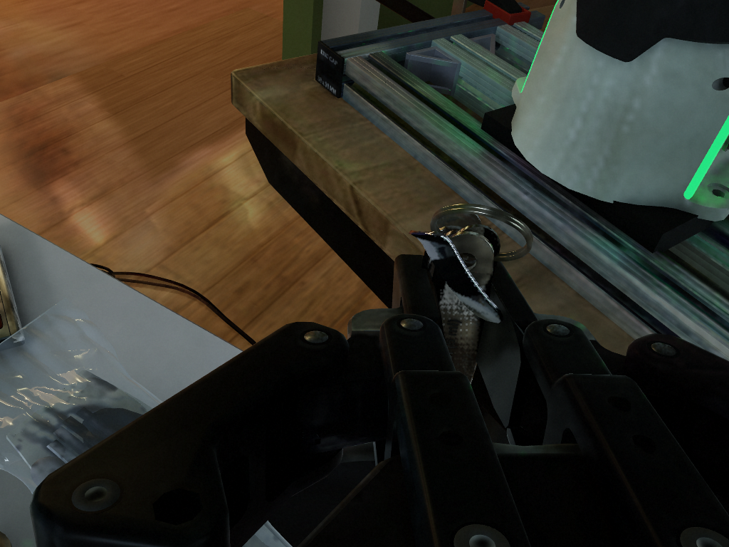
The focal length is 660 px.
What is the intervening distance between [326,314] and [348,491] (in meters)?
1.174

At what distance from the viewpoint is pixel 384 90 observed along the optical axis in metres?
0.529

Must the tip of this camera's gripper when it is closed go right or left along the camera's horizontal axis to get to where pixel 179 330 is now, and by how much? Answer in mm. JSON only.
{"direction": "left", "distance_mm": 133}

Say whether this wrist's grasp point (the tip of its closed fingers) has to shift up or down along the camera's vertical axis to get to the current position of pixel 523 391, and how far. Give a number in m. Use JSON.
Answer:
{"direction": "down", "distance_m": 0.018}

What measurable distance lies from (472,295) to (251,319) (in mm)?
1288

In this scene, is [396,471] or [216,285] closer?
[396,471]

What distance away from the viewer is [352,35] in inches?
23.36

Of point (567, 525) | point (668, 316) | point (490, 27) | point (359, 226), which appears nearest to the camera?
point (567, 525)

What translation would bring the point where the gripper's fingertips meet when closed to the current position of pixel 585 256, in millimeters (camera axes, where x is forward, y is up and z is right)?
(247, 16, 120)

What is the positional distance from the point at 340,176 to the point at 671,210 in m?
0.232

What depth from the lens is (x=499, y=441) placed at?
57.4 centimetres

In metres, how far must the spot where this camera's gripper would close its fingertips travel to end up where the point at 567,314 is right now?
0.272

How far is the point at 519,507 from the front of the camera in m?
0.085

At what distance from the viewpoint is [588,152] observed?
41.6 cm

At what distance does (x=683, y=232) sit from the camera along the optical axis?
42.3cm

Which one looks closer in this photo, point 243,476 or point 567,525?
point 567,525

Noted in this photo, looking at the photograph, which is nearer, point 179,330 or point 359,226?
point 179,330

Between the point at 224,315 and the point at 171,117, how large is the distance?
836 mm

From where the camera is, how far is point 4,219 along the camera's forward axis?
1.488ft

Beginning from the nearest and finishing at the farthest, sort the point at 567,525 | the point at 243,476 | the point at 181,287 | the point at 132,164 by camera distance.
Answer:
the point at 567,525
the point at 243,476
the point at 181,287
the point at 132,164

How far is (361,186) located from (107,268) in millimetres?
1096

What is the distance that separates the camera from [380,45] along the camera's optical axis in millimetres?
585

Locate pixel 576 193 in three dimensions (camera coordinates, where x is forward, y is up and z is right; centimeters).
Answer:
(44.5, 5.4, 14.4)

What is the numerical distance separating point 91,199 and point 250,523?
5.492 feet

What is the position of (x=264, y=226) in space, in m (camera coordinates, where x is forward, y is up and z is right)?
(1.624, 0.117, -0.248)

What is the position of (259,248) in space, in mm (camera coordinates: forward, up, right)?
(1562, 60, -250)

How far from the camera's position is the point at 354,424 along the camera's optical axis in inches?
4.74
